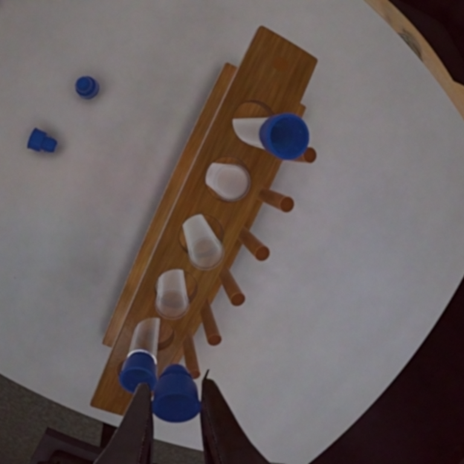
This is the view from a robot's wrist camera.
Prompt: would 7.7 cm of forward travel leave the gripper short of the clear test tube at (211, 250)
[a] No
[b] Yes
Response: a

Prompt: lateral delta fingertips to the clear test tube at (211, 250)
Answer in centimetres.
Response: 1.7 cm right

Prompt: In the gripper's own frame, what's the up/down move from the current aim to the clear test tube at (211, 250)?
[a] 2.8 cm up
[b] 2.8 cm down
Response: a

